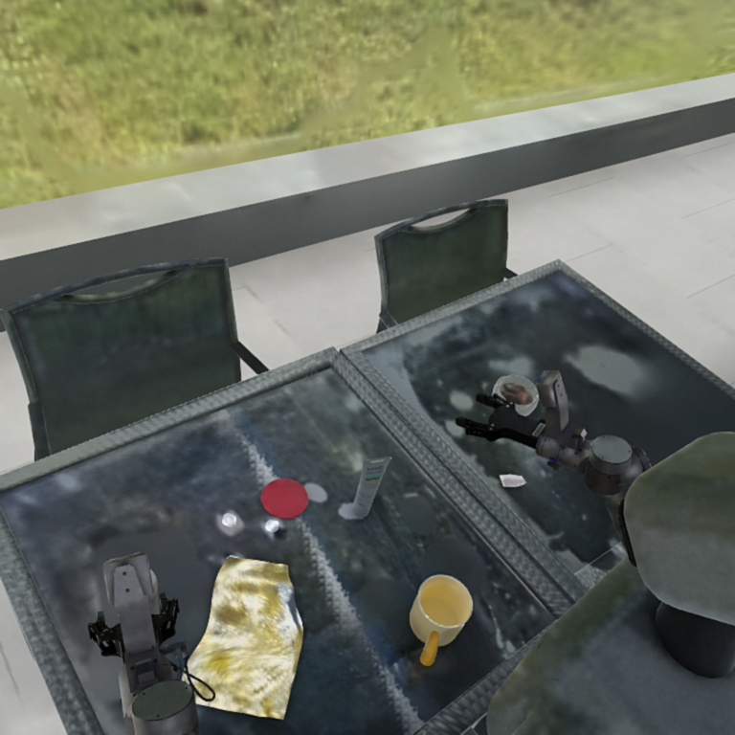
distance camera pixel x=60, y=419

1.54 m

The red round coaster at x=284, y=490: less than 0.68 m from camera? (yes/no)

no

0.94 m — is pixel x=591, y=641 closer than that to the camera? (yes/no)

yes

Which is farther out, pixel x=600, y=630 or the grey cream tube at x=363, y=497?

the grey cream tube at x=363, y=497

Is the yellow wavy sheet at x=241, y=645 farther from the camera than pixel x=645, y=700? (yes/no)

yes

